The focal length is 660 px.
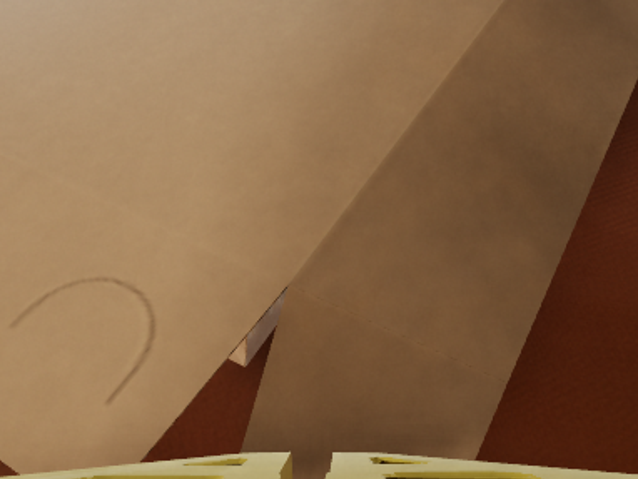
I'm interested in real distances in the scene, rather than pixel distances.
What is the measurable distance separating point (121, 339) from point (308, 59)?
2.70 inches

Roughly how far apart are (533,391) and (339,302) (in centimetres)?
6.9

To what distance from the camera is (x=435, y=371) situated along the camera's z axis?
90mm

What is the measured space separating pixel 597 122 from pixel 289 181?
63 mm

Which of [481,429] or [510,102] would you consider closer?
[481,429]

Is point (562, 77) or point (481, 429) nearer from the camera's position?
point (481, 429)

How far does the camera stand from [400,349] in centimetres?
9.1

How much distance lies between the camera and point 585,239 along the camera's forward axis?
0.169 metres

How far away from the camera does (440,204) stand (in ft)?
0.350

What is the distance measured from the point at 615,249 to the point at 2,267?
141 mm

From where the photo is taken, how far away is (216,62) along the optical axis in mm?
129

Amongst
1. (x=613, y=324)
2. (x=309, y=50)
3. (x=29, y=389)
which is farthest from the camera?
(x=613, y=324)

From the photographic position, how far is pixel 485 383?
91 millimetres

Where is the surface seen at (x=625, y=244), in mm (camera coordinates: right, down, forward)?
(79, 1, 168)

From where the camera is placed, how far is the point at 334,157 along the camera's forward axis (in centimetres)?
11.0

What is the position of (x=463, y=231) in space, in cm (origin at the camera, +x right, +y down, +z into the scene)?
(2.3, -0.1, 10.4)

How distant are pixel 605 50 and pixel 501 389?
3.43 inches

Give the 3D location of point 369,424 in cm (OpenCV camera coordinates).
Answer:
(0.7, 2.4, 8.6)

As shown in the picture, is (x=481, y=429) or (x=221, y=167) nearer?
(x=481, y=429)

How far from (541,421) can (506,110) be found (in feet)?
0.213

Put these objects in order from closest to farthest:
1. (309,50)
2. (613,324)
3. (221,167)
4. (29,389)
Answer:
(29,389) < (221,167) < (309,50) < (613,324)

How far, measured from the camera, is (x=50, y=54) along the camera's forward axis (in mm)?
132

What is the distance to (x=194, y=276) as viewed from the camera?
0.309 ft
